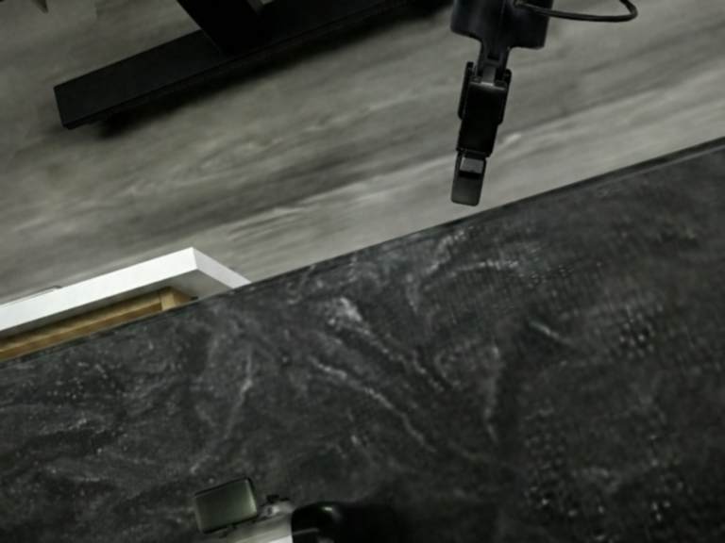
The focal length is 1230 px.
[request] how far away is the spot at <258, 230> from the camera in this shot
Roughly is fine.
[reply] 6 feet.
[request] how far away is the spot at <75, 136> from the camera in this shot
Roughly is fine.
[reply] 6 feet.
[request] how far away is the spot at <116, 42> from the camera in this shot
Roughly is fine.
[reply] 6 feet.
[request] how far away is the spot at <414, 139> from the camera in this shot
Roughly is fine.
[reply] 6 feet.
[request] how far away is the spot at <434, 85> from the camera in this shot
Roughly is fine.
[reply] 6 feet.
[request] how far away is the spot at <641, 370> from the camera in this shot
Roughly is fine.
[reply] 3 feet.
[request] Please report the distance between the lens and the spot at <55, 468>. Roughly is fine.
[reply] 3 feet.
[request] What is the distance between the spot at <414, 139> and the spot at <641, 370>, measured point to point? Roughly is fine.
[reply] 3 feet.
